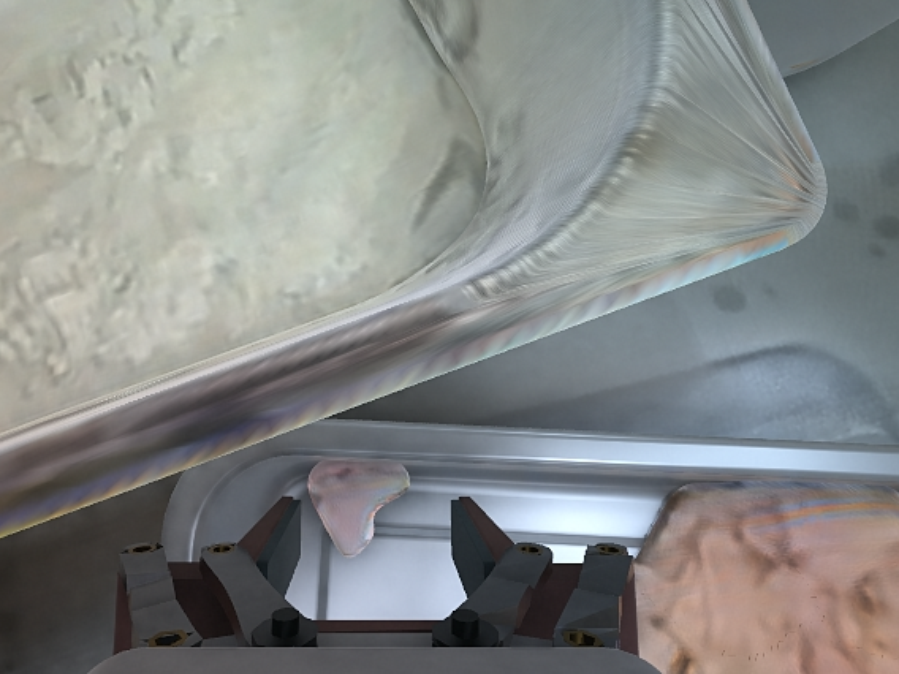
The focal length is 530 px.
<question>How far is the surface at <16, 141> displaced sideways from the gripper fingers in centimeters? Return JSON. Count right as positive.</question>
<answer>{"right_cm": -14.5}</answer>
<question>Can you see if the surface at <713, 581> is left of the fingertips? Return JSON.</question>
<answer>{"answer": false}</answer>
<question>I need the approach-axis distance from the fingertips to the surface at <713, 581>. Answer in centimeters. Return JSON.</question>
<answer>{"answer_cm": 1.4}</answer>
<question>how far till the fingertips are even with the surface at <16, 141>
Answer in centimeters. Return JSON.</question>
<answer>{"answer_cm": 0.6}</answer>
